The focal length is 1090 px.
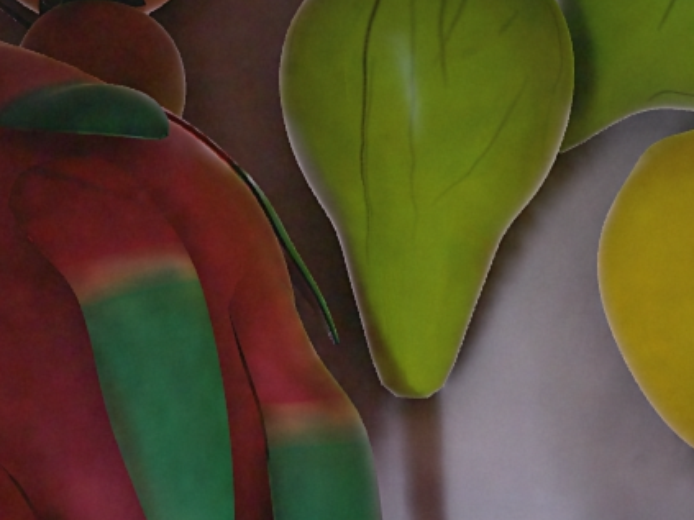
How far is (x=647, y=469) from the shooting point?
0.231m

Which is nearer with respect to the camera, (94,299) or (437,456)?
(94,299)

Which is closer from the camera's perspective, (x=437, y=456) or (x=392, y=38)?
(x=392, y=38)

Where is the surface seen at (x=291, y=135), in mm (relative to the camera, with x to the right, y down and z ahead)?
(-12, -27, 238)

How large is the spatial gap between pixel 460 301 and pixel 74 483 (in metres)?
0.091

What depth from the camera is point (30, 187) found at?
18.3 centimetres

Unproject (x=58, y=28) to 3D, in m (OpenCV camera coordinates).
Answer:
(-0.065, -0.052, 0.251)

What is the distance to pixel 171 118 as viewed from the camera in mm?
218

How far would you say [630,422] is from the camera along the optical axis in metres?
0.237

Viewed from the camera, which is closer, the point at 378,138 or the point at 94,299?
the point at 94,299

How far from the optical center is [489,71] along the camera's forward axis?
0.696 feet

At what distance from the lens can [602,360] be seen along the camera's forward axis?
0.246 m

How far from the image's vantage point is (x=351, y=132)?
8.70 inches

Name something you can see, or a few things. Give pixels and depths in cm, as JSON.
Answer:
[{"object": "green pear", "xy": [404, 112], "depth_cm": 21.4}, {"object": "red dragon fruit", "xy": [135, 333], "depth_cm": 17.3}]

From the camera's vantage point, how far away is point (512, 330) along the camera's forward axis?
252 millimetres

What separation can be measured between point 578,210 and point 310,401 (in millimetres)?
96

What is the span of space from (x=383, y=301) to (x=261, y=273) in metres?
0.038

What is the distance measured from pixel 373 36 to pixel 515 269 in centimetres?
7.1
